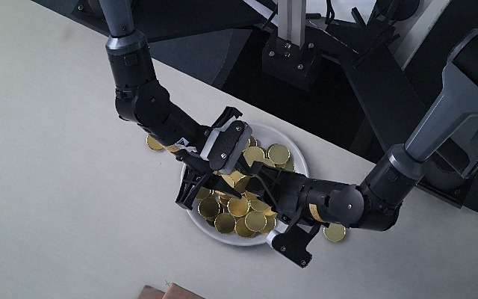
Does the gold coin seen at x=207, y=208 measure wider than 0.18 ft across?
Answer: Nope.
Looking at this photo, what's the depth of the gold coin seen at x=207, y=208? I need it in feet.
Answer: About 7 ft.
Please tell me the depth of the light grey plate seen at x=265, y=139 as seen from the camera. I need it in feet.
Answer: About 7 ft.
